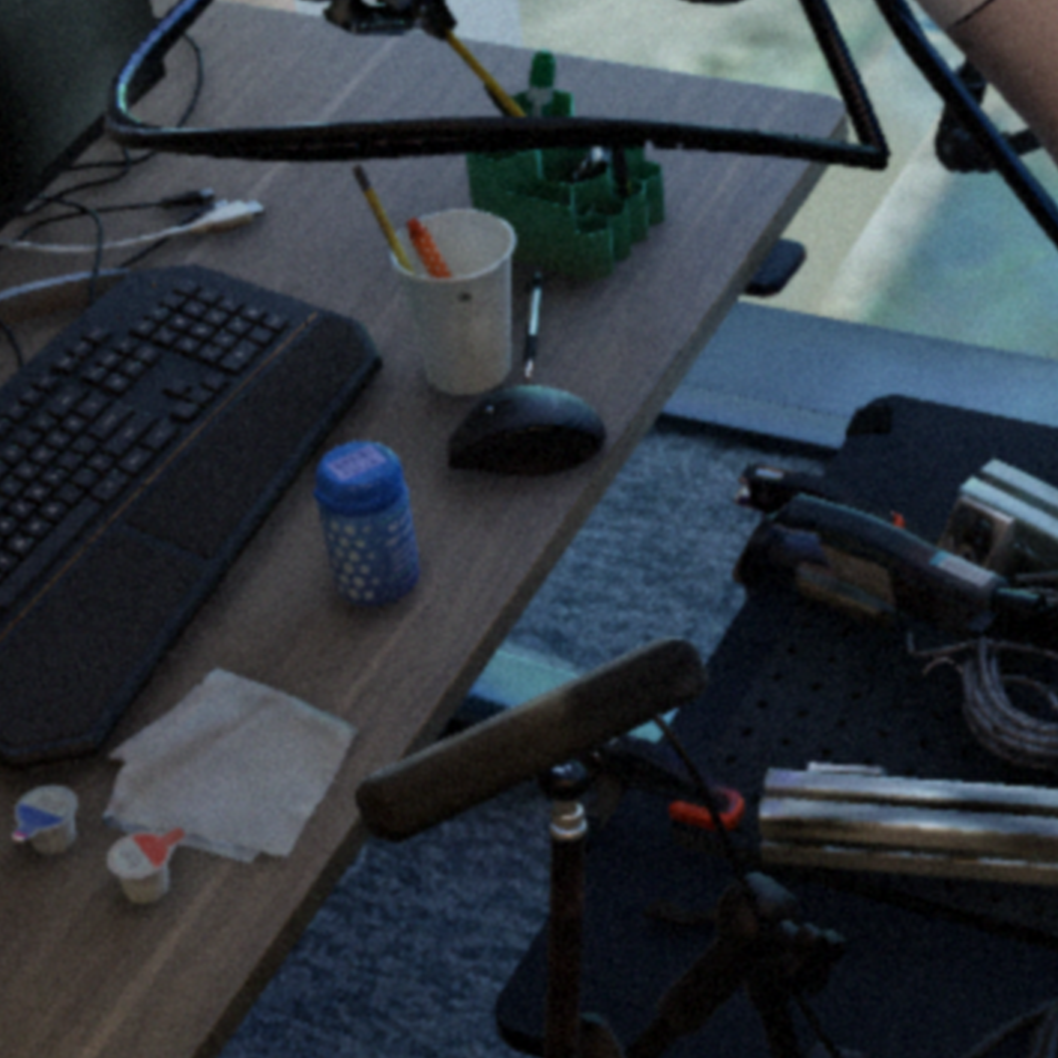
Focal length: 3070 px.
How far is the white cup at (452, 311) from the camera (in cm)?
215.7
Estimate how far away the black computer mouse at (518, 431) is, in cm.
210.8
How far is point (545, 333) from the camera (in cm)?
220.9
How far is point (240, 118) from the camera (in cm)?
250.4
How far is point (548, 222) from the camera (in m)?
2.246
